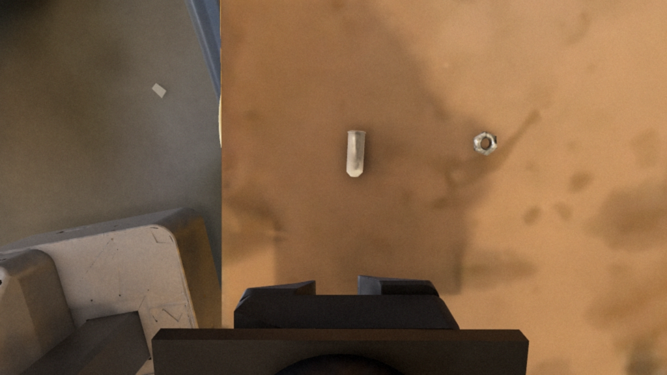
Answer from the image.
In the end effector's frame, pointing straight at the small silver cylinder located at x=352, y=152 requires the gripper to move up.
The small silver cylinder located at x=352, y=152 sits 7.5 cm from the gripper's fingertips.
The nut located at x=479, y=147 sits 11.1 cm from the gripper's fingertips.
